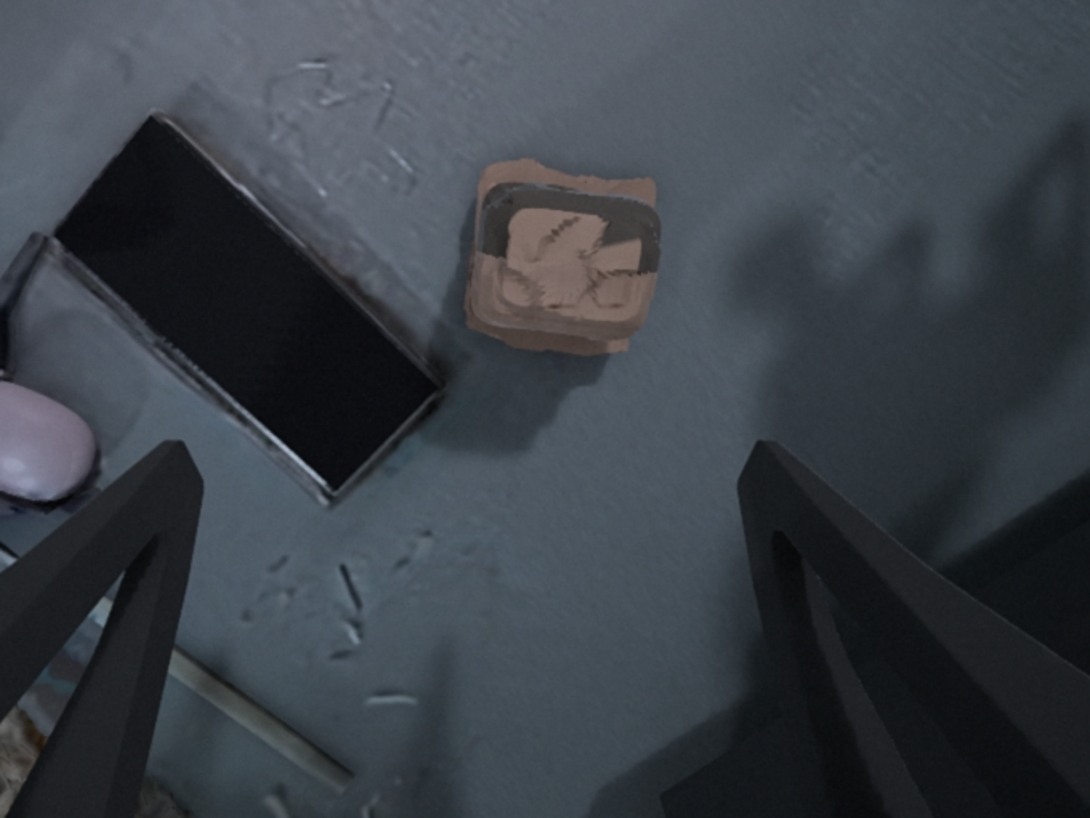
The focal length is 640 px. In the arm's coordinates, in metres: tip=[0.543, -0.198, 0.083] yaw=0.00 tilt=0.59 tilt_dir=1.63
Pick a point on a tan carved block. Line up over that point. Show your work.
Tan carved block: pixel (528, 268)
Going straight down, the gripper lands at: (488, 332)
Offset right in the image ≈ 0.013 m
Offset up in the image ≈ 0.031 m
Image right, in the arm's axes = (cos(yaw), sin(yaw)) = (cos(0.00), sin(0.00)) = (1.000, 0.000)
Image up, in the arm's axes = (-sin(yaw), cos(yaw)) = (0.000, 1.000)
Move = offset right × image right + offset up × image up = 0.013 × (1.000, 0.000) + 0.031 × (0.000, 1.000) = (0.013, 0.031) m
New position = tip + move = (0.543, -0.198) + (0.013, 0.031) = (0.556, -0.167) m
Length of the move = √(0.013² + 0.031²) = 0.034 m
Lined up to begin with (within 0.02 m)? 0.034 ≥ 0.02, so no
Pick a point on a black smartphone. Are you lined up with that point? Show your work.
Black smartphone: pixel (276, 328)
Going straight down, the gripper lands at: (488, 332)
Offset right in the image ≈ -0.091 m
Offset up in the image ≈ 0.003 m
Image right, in the arm's axes = (cos(yaw), sin(yaw)) = (cos(0.00), sin(0.00)) = (1.000, 0.000)
Image up, in the arm's axes = (-sin(yaw), cos(yaw)) = (0.000, 1.000)
Move = offset right × image right + offset up × image up = -0.091 × (1.000, 0.000) + 0.003 × (0.000, 1.000) = (-0.091, 0.003) m
New position = tip + move = (0.543, -0.198) + (-0.091, 0.003) = (0.452, -0.195) m
Length of the move = √((-0.091)² + 0.003²) = 0.091 m
Lined up (within 0.02 m)? 0.091 ≥ 0.02, so no
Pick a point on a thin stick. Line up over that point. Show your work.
Thin stick: pixel (322, 761)
Going straight down, the gripper lands at: (488, 332)
Offset right in the image ≈ -0.083 m
Offset up in the image ≈ -0.216 m
Image right, in the arm's axes = (cos(yaw), sin(yaw)) = (cos(0.00), sin(0.00)) = (1.000, 0.000)
Image up, in the arm's axes = (-sin(yaw), cos(yaw)) = (0.000, 1.000)
Move = offset right × image right + offset up × image up = -0.083 × (1.000, 0.000) + (-0.216) × (0.000, 1.000) = (-0.083, -0.216) m
New position = tip + move = (0.543, -0.198) + (-0.083, -0.216) = (0.460, -0.414) m
Length of the move = √((-0.083)² + (-0.216)²) = 0.231 m
Lined up to begin with (within 0.02 m)? 0.231 ≥ 0.02, so no
